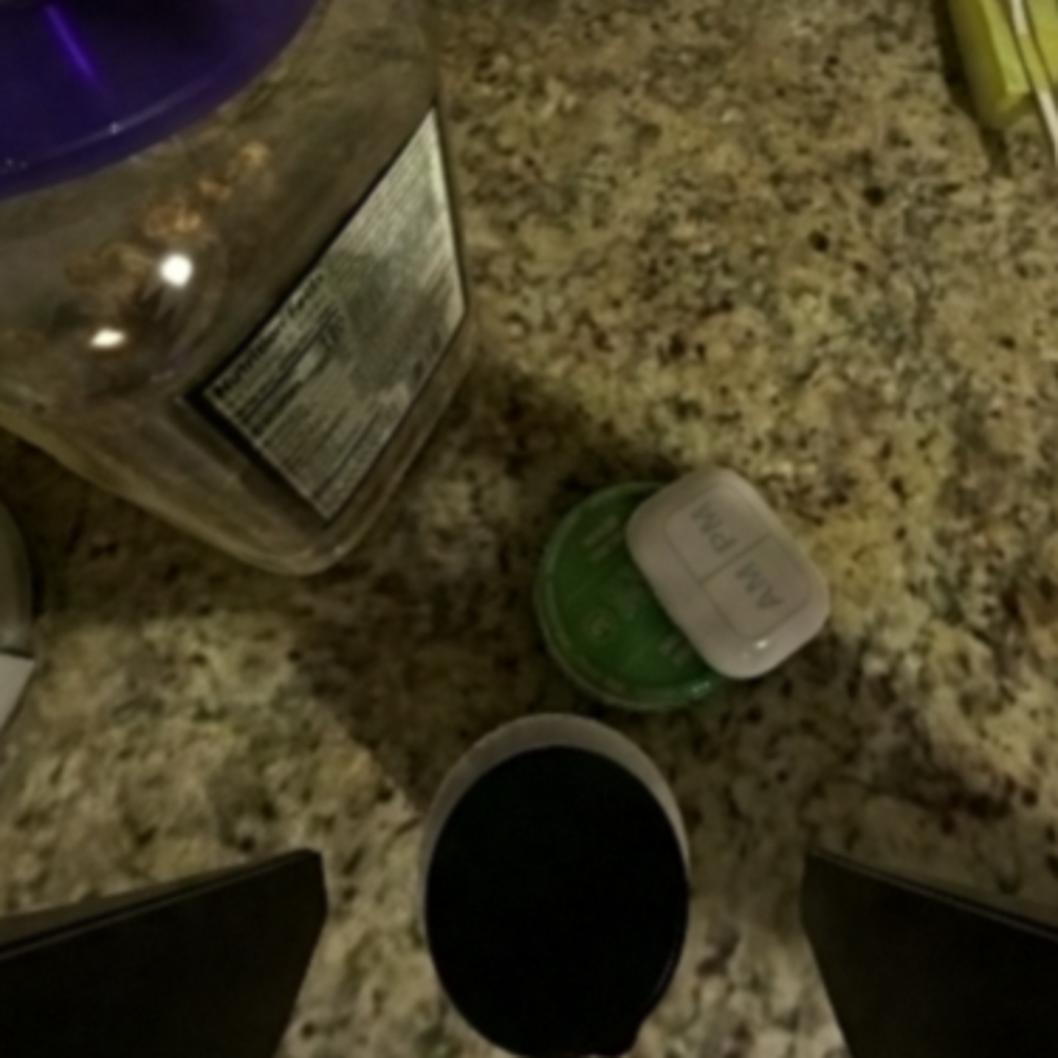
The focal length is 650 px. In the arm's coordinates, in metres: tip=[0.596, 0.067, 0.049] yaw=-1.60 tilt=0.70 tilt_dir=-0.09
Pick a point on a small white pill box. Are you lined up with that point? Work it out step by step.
Small white pill box: at (729, 585)
Going straight down, the gripper lands at: (562, 871)
Offset right in the picture ≈ 0.049 m
Offset up in the picture ≈ 0.057 m
Picture right, in the arm's axes = (cos(yaw), sin(yaw)) = (cos(-1.60), sin(-1.60)) = (-0.029, -1.000)
Picture up, in the arm's axes = (-sin(yaw), cos(yaw)) = (1.000, -0.029)
Move = offset right × picture right + offset up × picture up = 0.049 × (-0.029, -1.000) + 0.057 × (1.000, -0.029) = (0.056, -0.051) m
Target = tip + move = (0.596, 0.067) + (0.056, -0.051) = (0.652, 0.016) m
Length of the move = √(0.056² + (-0.051)²) = 0.076 m
Lined up (within 0.02 m)? 0.076 ≥ 0.02, so no
